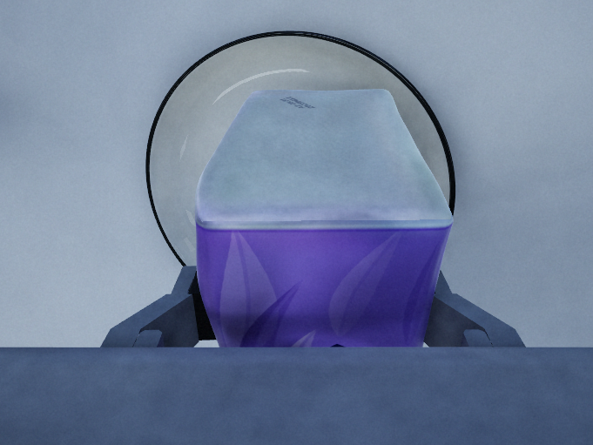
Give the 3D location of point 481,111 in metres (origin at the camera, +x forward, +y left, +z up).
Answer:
(0.257, -0.104, 0.062)

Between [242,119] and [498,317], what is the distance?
240 mm

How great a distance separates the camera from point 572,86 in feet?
0.80

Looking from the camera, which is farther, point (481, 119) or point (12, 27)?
point (12, 27)

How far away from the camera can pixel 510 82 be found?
248 mm

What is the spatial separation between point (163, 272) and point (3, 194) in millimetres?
134

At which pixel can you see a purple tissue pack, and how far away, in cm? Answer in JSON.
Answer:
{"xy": [315, 189], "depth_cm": 11.3}

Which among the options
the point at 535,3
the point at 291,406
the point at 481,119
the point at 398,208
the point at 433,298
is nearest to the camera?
the point at 291,406

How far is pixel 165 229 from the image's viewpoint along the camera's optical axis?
0.964 feet

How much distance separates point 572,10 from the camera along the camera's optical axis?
0.23 meters

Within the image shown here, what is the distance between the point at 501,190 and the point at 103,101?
0.847 feet

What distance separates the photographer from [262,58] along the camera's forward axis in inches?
9.99

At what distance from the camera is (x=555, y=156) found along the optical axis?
0.26 m

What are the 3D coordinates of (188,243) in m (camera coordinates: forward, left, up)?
(0.305, 0.072, -0.014)

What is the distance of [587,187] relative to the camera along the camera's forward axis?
0.26 metres

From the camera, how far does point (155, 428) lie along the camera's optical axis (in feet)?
0.27

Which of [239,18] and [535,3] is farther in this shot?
[239,18]
